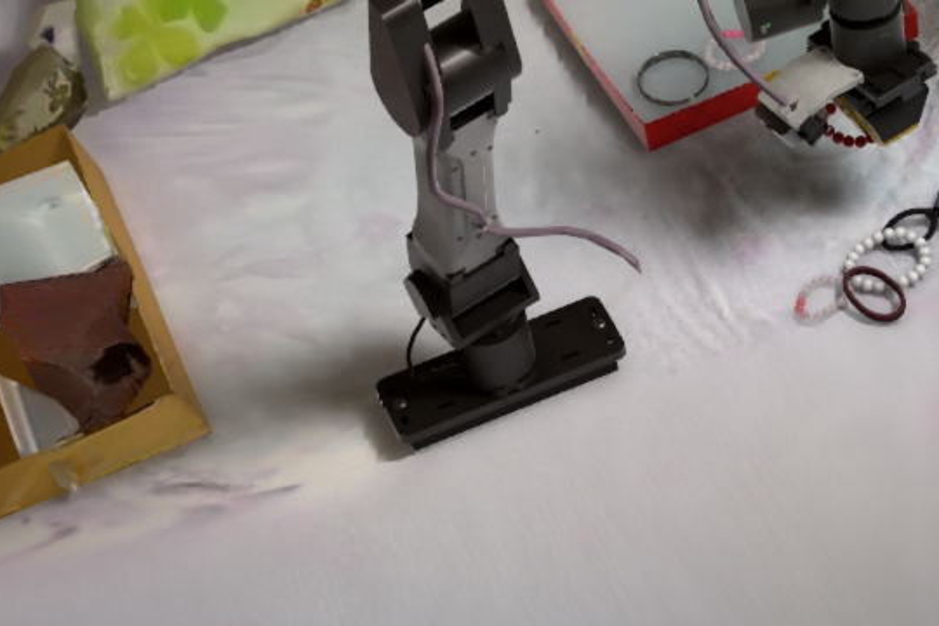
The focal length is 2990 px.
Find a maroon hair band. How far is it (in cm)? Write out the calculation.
Location: (873, 317)
Endpoints: (859, 309), (890, 278)
Apparent size = √((890 − 859)² + (309 − 278)²) = 44 px
Actual size ≈ 3.7 cm
Depth = focal length × actual size / apparent size = 2990 × 3.7 / 44 = 251.4 cm
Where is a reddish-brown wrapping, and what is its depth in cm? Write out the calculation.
Location: (47, 332)
Endpoints: (22, 363), (135, 338)
Apparent size = √((135 − 22)² + (363 − 338)²) = 116 px
Actual size ≈ 9.8 cm
Depth = focal length × actual size / apparent size = 2990 × 9.8 / 116 = 252.6 cm
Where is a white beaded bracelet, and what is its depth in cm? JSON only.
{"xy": [901, 232], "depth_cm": 245.6}
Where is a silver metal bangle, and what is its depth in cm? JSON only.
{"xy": [680, 56], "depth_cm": 266.5}
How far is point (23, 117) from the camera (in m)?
2.750
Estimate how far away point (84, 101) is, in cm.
277.7
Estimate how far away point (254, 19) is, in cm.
277.6
